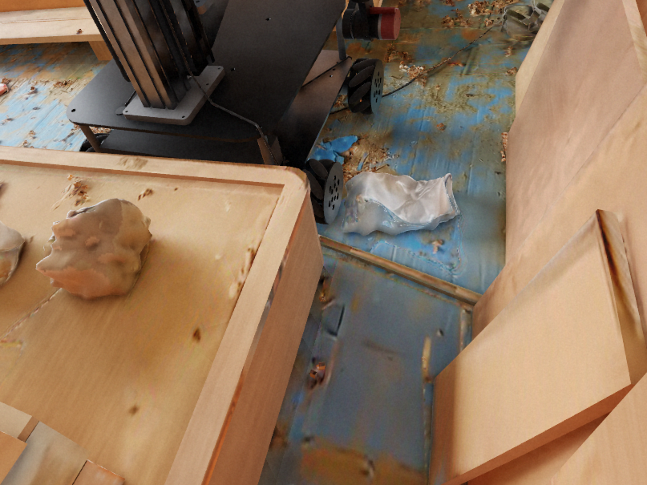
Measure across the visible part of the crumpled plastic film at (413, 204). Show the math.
True span ~ 24.6 cm
Opposite edges: (344, 203), (456, 205)
Span in the image = sqrt((456 - 344)**2 + (205 - 203)**2) = 112 px
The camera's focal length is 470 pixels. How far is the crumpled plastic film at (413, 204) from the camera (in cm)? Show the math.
Distance = focal length * true span / span in the image = 470 * 24.6 / 112 = 103.2 cm
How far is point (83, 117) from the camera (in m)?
1.08
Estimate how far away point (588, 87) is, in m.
0.71
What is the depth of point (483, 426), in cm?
62.0
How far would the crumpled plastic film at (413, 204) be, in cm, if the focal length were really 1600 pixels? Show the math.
Distance = focal length * true span / span in the image = 1600 * 24.6 / 112 = 351.4 cm
